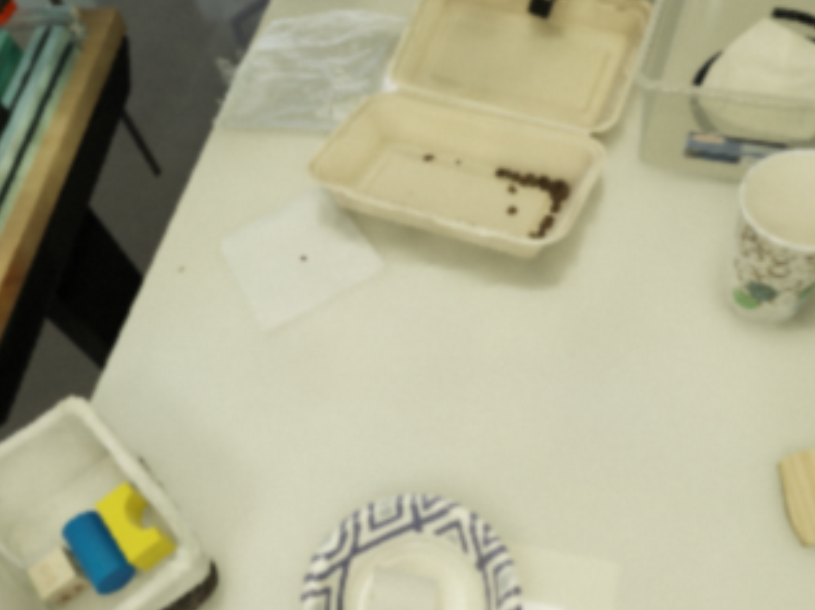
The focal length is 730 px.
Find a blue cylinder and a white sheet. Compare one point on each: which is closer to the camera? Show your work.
Blue cylinder: pixel (99, 551), depth ≈ 55.3 cm
White sheet: pixel (273, 284), depth ≈ 68.7 cm
Comparison: 55.3 < 68.7
Answer: blue cylinder
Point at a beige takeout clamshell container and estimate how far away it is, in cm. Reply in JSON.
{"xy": [517, 115], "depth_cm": 68.1}
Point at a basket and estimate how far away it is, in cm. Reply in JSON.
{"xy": [29, 504], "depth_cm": 59.6}
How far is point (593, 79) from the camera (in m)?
0.703
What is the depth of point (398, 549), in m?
0.552
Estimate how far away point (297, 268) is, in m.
0.691
